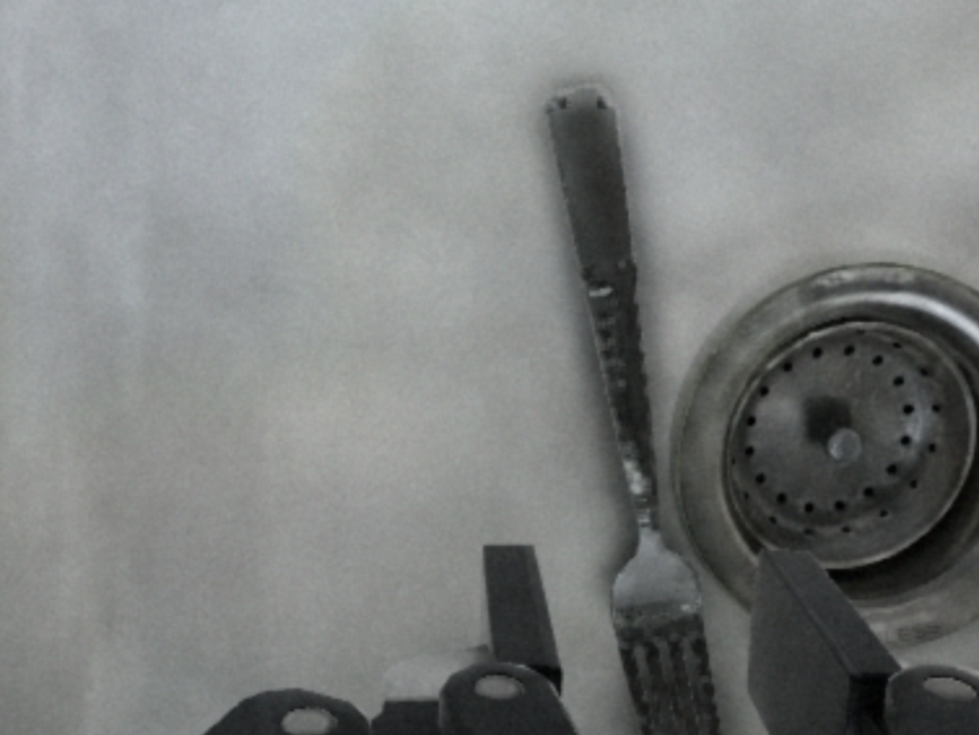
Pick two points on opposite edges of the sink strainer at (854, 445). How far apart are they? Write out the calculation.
Actual span ≈ 7.5 cm
Edges: (727, 445), (975, 445)
Span in the image = 975 − 727 = 248 px
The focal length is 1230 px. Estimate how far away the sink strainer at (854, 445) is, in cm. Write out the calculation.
Distance from the camera = focal length × actual span / span in the image = 1230 × 7.5 / 248 = 37.2 cm
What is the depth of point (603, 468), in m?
0.353
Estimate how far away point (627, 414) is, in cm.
34.0
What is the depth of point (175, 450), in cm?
34.3
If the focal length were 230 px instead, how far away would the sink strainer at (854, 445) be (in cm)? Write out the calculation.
Distance from the camera = focal length × actual span / span in the image = 230 × 7.5 / 248 = 7.0 cm
